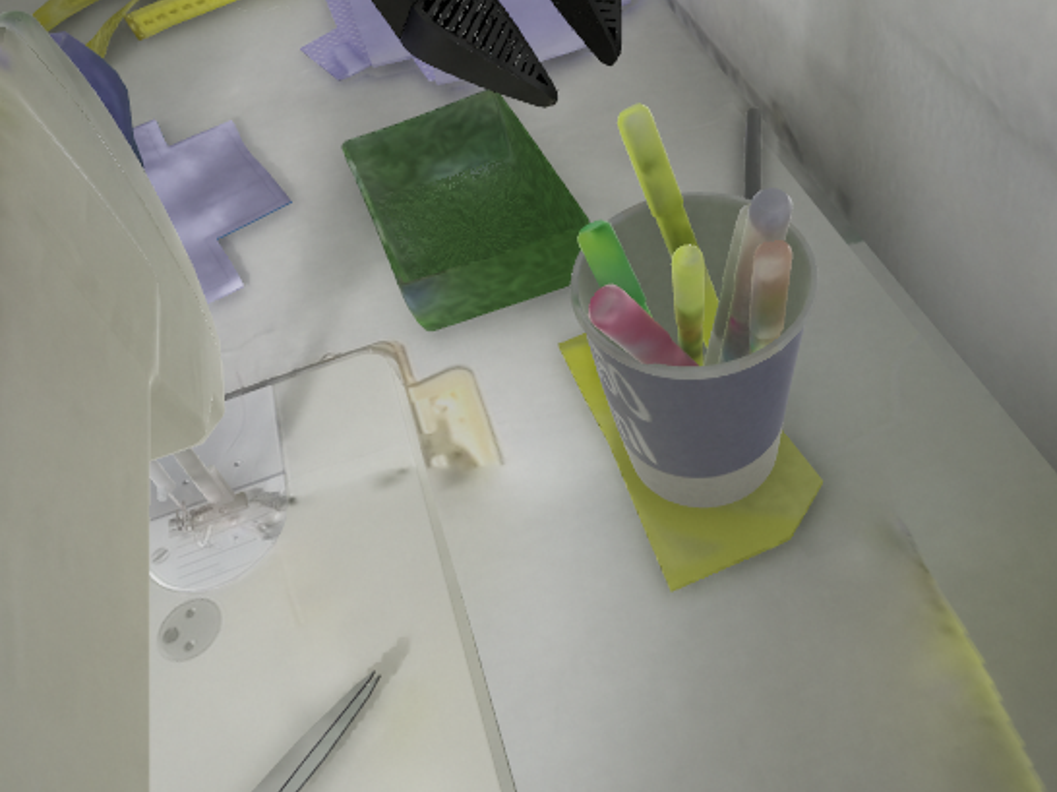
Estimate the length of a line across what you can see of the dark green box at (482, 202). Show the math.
Real size ≈ 9.3 cm
Edge pixels: (381, 244), (556, 172)
Size in the image = √((556 - 381)² + (244 - 172)²) = 189 px
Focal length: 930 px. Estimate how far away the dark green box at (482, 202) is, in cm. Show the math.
Depth = focal length · real size / size in the image = 930 · 9.3 / 189 = 45.8 cm
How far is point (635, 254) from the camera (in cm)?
35.2
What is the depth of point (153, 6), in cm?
67.4
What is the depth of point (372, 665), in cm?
34.6
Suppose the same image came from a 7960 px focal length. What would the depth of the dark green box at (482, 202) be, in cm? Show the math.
Depth = focal length · real size / size in the image = 7960 · 9.3 / 189 = 391.7 cm
